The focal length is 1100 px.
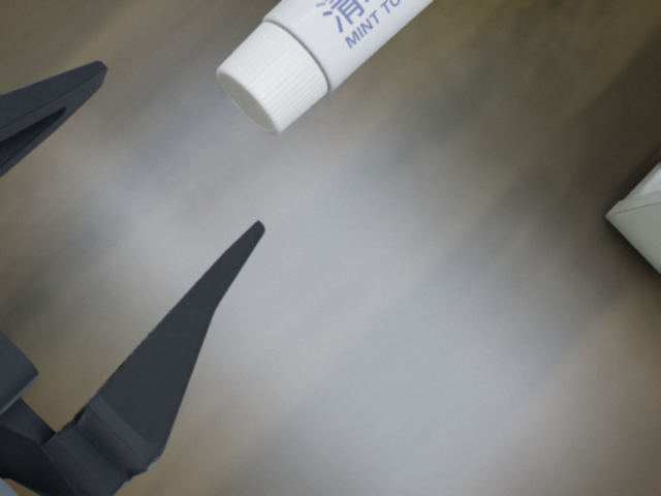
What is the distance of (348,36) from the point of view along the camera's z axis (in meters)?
0.295

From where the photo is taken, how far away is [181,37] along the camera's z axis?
20.00 inches

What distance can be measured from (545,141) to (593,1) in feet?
0.242

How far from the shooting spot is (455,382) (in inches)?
20.30

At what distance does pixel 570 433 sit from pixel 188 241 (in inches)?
7.96

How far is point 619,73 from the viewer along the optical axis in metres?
0.536

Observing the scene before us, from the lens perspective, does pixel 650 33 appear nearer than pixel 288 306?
No

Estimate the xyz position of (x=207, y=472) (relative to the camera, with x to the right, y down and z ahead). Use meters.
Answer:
(-0.056, 0.102, 0.497)

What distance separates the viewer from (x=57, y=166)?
1.629 ft

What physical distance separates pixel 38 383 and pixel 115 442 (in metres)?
0.254

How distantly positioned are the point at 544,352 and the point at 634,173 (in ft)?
0.324

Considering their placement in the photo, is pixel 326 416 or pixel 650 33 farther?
pixel 650 33

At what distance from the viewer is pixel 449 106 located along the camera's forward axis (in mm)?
524

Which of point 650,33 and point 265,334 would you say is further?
point 650,33

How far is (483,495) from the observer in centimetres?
51.4

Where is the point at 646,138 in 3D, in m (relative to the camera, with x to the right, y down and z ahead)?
(0.154, -0.053, 0.536)

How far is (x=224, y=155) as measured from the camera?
0.507m

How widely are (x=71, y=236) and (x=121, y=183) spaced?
33 mm

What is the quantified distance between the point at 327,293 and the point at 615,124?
0.164 m

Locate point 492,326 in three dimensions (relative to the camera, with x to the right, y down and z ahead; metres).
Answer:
(0.077, 0.037, 0.520)

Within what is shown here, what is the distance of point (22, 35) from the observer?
49.8cm
